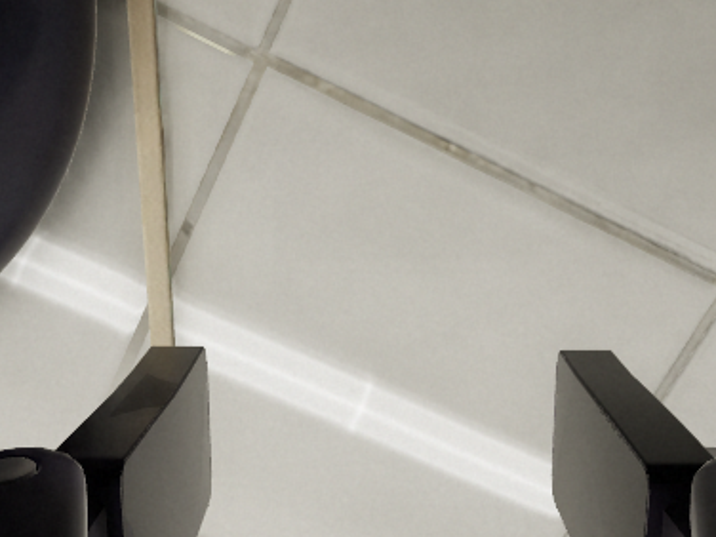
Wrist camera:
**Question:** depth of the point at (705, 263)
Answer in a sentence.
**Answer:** I'd estimate 0.179 meters.

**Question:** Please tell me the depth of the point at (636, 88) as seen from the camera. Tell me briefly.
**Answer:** Maybe 0.168 meters.

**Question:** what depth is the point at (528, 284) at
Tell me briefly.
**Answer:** 0.182 meters from the camera.

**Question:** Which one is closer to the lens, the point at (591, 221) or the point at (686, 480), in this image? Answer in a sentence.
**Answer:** That's the point at (686, 480).

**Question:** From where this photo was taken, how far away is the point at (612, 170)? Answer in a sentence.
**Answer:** Its depth is about 0.173 meters.

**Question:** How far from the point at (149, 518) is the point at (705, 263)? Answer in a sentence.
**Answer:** It comes to 0.137 meters.

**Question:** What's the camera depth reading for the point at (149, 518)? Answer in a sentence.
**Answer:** It's 0.085 meters away.

